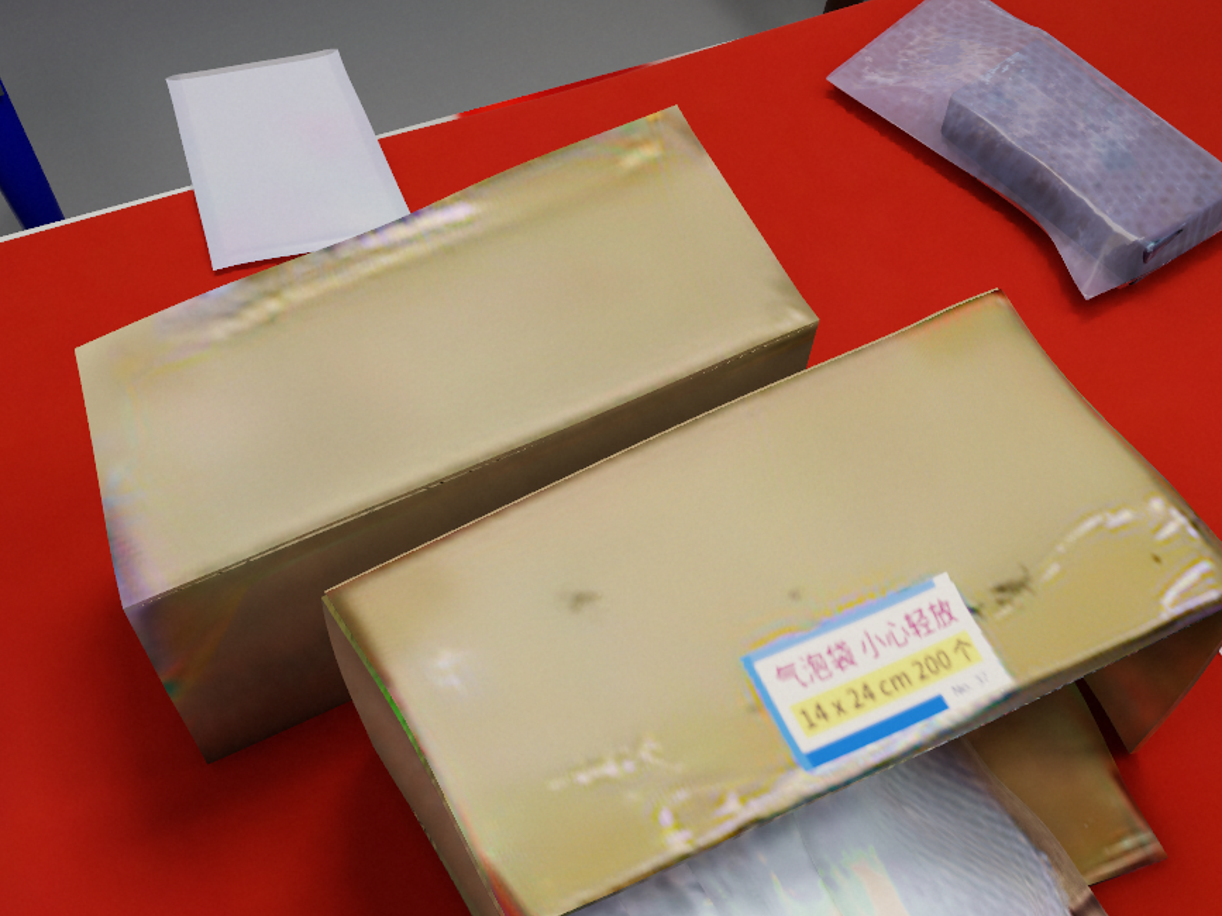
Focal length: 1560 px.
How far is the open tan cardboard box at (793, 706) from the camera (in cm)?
65.1
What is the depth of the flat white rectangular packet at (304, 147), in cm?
98.7
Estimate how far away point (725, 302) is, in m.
0.702
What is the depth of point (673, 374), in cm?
68.4
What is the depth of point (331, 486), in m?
0.671
